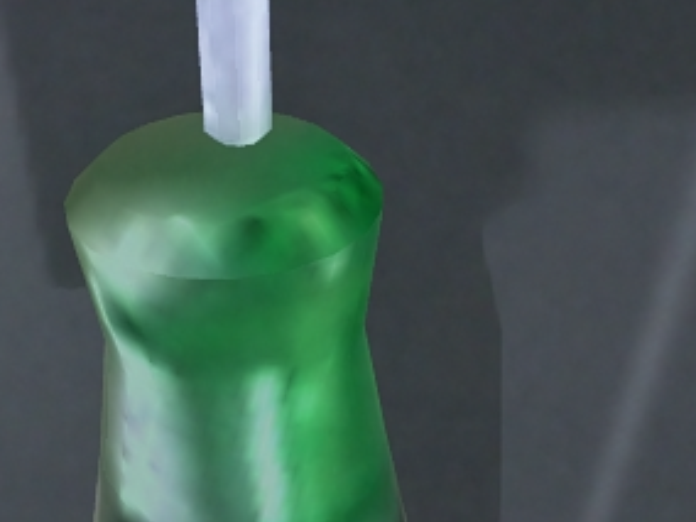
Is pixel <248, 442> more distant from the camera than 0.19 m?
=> no
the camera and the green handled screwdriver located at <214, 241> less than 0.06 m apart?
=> no
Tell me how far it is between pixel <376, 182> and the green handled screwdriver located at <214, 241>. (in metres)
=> Straight line: 0.018 m.
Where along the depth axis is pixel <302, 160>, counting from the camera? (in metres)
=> Roughly 0.100 m from the viewpoint.
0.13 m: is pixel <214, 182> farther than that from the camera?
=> no
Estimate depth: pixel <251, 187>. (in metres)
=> It's 0.096 m away.
